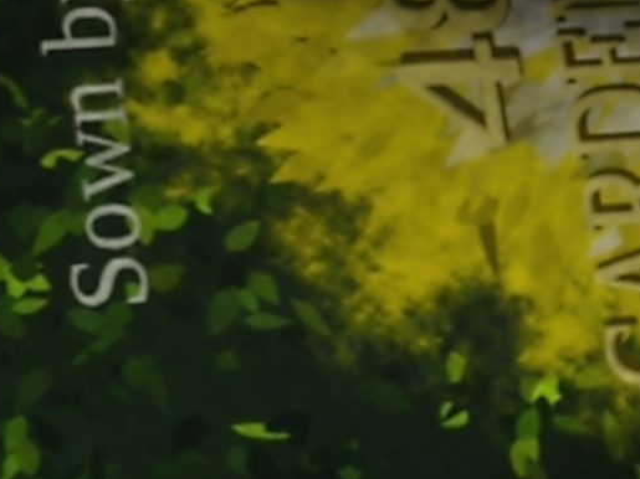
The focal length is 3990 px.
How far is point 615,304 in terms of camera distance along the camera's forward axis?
46.5 cm

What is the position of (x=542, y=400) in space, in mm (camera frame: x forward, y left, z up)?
(458, -26, -18)

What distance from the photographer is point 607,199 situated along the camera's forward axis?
470mm

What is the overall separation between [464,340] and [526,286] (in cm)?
1.0

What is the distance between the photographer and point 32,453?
448 millimetres

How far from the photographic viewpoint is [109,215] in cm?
46.2

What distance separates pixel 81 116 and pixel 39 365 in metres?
0.03

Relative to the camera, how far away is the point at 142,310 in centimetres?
45.7

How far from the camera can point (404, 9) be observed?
478 millimetres

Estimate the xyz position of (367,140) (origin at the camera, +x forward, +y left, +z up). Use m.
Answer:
(0.470, -0.006, 0.012)

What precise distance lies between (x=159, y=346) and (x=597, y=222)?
0.05 meters

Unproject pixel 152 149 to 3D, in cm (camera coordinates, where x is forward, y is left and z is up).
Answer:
(46.6, 2.0, 1.0)

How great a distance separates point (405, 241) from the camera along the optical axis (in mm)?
465

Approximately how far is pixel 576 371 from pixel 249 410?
3.8 cm

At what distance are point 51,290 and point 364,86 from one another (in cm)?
4.6

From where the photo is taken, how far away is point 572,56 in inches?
18.82

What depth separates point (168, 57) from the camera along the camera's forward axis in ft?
1.55

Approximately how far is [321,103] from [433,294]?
0.03 meters
